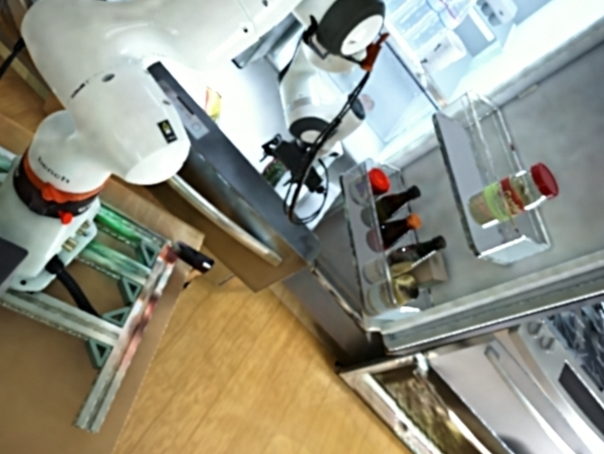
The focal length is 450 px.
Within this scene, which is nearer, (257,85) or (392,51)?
(392,51)

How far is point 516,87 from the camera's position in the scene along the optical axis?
0.90m

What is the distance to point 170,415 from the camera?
5.075 ft

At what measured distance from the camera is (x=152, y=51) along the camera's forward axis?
0.56m

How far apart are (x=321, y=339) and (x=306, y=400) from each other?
26.1cm

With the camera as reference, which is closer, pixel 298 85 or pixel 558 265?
pixel 558 265

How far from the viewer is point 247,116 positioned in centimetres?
135.2

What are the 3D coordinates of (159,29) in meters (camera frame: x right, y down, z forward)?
(-0.161, -0.225, 0.518)

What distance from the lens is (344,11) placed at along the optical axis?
0.58m

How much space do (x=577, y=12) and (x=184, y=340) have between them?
5.089ft

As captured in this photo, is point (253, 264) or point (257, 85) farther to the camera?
point (257, 85)

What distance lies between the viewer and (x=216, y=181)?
101.0cm

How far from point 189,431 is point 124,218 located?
0.98 meters

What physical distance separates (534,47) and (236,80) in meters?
0.81

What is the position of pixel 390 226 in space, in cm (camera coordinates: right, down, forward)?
(19.8, -0.2, 102.0)

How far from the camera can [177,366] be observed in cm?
163.2

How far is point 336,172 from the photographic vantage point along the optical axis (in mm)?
1391

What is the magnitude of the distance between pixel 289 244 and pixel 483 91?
23.29 inches

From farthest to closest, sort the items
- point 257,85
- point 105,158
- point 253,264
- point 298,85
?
point 257,85, point 253,264, point 298,85, point 105,158

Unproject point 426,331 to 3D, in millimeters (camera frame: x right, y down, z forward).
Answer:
(269, 225, 979)

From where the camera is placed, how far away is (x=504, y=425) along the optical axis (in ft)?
5.81

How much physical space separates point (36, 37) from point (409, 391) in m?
1.80

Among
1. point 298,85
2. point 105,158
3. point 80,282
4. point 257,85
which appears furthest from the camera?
point 257,85
